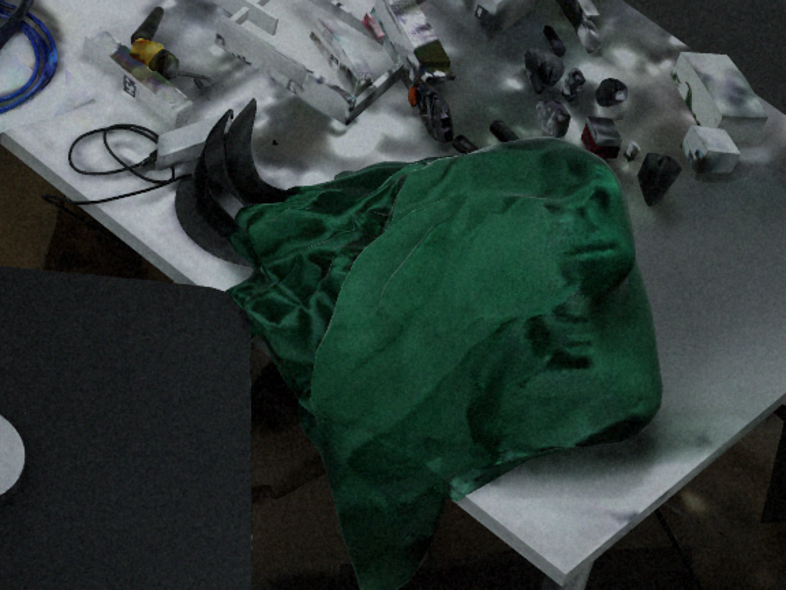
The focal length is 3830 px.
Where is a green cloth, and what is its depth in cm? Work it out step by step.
Pixel: (501, 241)
Opposite edges: (297, 408), (635, 255)
Apparent size = √((635 - 297)² + (408 - 255)²) = 371 px
Actual size ≈ 42.1 cm
Distance = focal length · actual size / apparent size = 3830 · 42.1 / 371 = 434.6 cm
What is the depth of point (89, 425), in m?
4.25
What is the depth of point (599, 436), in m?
4.28
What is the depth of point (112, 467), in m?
4.21
